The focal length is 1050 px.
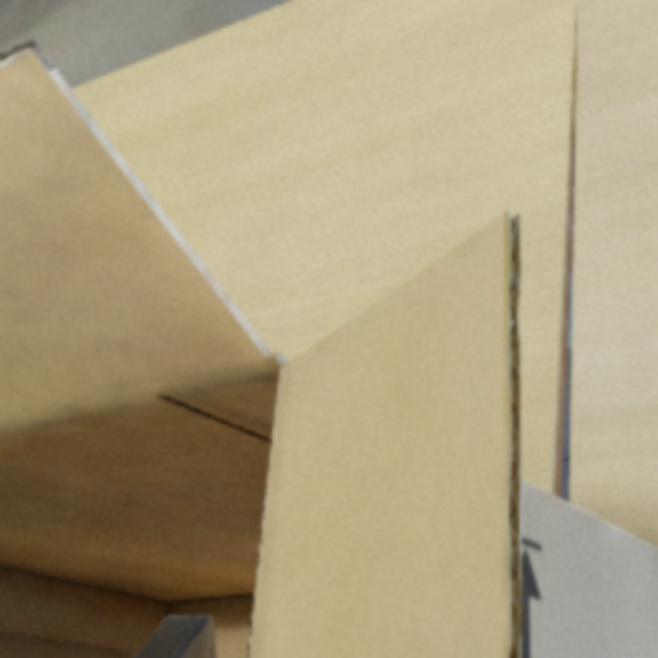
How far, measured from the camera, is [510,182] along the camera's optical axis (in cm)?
63.1

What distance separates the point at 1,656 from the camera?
58.5 centimetres

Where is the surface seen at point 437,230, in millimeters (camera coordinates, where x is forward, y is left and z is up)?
(656, -69, 62)

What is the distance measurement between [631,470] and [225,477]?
211 millimetres

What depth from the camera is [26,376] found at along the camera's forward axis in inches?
13.86

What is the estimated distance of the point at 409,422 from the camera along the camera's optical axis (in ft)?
0.72

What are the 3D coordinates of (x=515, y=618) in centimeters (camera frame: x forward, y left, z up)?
(17.4, -3.1, -4.9)

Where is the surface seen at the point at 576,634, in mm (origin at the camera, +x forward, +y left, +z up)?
(389, -94, -116)

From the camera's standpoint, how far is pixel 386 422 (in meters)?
0.23

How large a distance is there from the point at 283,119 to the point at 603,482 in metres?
0.41

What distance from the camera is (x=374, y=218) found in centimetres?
69.8

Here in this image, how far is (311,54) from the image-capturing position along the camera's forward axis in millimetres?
812

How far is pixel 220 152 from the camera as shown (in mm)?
838

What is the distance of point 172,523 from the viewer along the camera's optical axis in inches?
19.13
